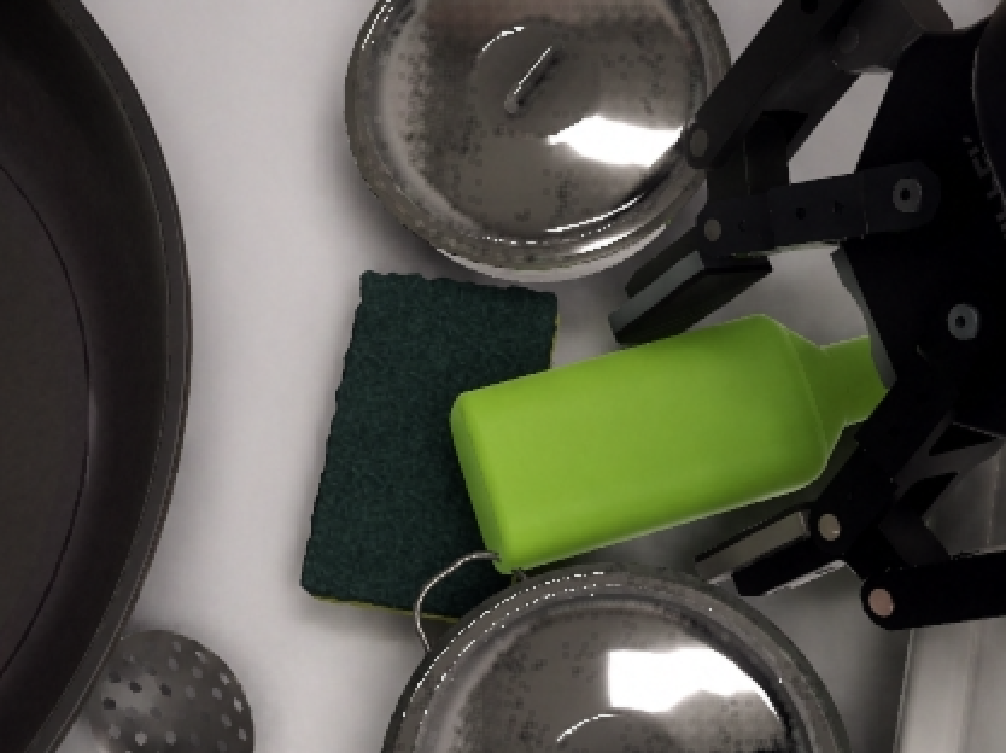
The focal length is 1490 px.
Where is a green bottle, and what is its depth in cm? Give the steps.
Position in the image: (744, 394)
Opposite edges: (468, 488), (844, 381)
Span in pixels = √((844 - 468)² + (488 - 381)²) = 391 px
Actual span ≈ 9.3 cm
Depth = focal length × actual span / span in pixels = 1490 × 9.3 / 391 = 35.4 cm
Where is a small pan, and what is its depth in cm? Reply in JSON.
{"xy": [493, 269], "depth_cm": 38.1}
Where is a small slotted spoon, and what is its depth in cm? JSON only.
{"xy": [191, 722], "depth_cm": 35.9}
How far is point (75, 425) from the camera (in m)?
0.386
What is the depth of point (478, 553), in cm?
34.0
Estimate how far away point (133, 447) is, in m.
0.376
